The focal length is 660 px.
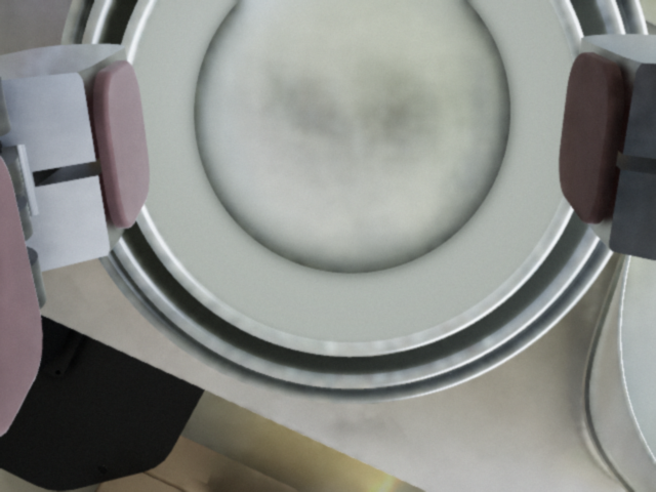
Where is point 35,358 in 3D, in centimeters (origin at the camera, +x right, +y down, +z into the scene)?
(-3.6, 1.4, 8.3)

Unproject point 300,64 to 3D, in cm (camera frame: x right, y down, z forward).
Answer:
(-1.1, -7.6, 27.9)

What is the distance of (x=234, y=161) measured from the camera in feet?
0.949

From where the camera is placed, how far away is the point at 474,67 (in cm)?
27.6

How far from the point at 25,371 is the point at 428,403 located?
0.368 metres

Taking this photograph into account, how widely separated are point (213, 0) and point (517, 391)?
0.297 m

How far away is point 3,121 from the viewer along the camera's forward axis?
0.095 metres

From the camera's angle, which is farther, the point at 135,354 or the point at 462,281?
the point at 135,354

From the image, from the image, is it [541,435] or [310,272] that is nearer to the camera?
[310,272]

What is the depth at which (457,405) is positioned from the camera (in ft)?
1.383

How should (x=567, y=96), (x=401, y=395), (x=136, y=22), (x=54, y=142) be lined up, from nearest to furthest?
1. (x=54, y=142)
2. (x=567, y=96)
3. (x=136, y=22)
4. (x=401, y=395)

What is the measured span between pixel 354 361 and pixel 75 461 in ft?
2.623

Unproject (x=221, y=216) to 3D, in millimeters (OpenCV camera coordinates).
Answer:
(-46, -13, 285)

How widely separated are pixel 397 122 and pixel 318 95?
3.5cm

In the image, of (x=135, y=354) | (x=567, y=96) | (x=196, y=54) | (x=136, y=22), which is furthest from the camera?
(x=135, y=354)

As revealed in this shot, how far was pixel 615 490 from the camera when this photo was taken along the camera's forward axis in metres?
0.431

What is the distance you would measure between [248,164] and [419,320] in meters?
0.106

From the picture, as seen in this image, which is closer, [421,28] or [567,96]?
[567,96]

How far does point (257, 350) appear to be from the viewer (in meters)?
0.237

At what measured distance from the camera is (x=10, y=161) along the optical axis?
0.322ft

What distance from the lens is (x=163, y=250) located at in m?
0.221

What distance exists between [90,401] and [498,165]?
2.492ft

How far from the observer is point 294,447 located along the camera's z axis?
1.176 metres
